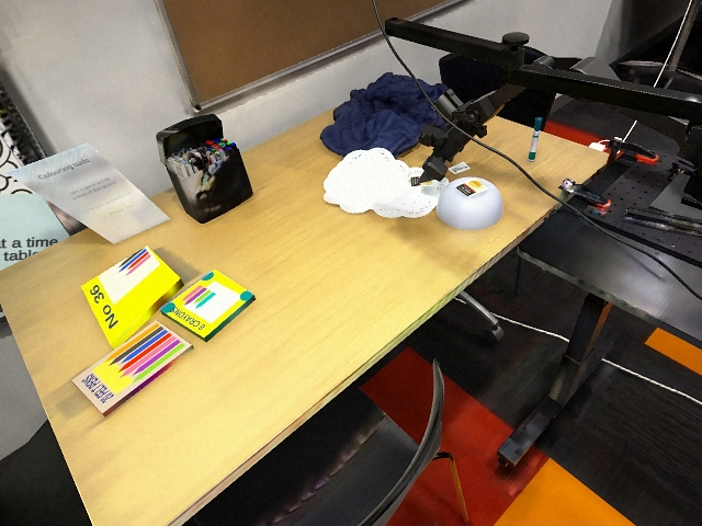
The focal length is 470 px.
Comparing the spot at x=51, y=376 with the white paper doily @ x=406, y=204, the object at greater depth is the white paper doily @ x=406, y=204.
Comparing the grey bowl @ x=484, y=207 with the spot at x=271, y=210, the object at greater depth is the spot at x=271, y=210.
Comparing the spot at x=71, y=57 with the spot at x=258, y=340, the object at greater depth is the spot at x=71, y=57.
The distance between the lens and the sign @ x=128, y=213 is 1.26 m.
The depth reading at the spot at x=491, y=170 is 1.35 m.
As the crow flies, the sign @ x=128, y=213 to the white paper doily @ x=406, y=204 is 0.75 m.
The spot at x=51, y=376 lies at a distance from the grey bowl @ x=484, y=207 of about 1.04 m.
